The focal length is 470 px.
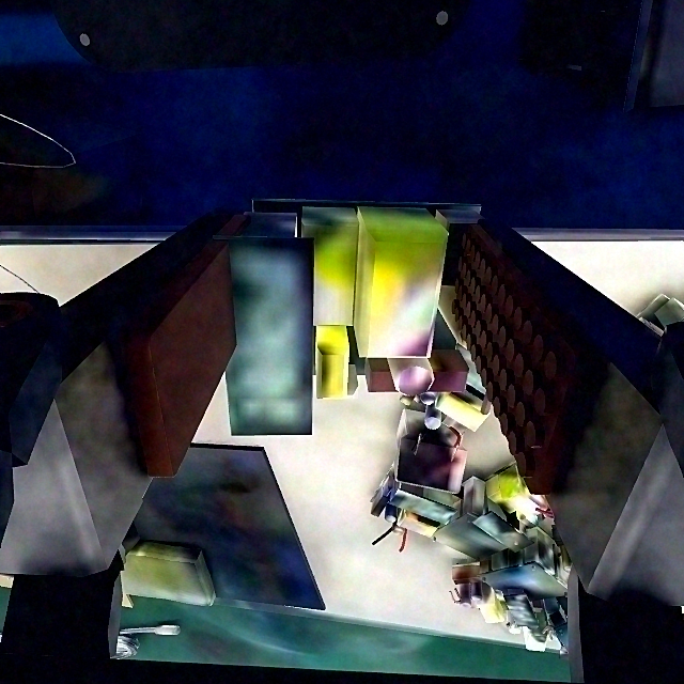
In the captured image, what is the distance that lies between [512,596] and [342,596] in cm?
17.0

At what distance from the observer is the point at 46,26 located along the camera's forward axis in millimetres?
908

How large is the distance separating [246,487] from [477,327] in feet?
1.108

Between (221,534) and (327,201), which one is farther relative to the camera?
(221,534)

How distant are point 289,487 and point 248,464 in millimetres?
40

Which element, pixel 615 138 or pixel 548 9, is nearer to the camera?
pixel 548 9

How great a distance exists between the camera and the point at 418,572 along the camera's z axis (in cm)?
41.2

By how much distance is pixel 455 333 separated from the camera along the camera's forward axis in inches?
3.92

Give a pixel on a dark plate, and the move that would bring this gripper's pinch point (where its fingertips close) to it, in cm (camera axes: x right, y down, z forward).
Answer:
(223, 518), offset (-10.5, 17.0, 30.7)

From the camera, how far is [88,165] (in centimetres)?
82.3

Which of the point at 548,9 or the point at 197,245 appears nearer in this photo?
the point at 197,245

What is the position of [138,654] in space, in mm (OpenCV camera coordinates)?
(-270, 415, 622)

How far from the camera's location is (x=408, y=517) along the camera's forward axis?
0.331 meters

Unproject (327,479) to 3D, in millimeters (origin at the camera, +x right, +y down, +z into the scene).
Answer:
(-11, 107, 366)

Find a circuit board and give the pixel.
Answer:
(515, 597)

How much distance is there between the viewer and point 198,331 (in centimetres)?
6.4

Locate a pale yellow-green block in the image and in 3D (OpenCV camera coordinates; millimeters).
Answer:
[165, 580], at (-170, 230, 451)

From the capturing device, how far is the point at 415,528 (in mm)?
336

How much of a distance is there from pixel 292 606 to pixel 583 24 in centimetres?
67.3

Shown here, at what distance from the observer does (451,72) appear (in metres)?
0.842
